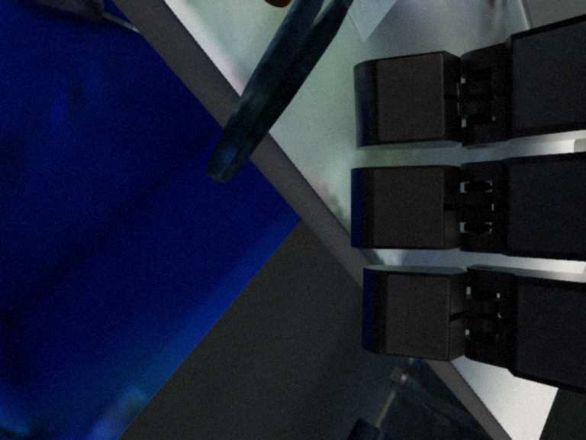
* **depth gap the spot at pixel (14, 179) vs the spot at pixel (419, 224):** 23.0 cm.
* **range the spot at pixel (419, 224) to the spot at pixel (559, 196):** 4.0 cm.
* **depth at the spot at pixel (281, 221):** 29.4 cm.
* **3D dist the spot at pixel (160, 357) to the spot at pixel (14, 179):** 23.9 cm.
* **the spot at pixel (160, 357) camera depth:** 24.9 cm.
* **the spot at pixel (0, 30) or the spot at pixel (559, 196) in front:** The spot at pixel (559, 196).
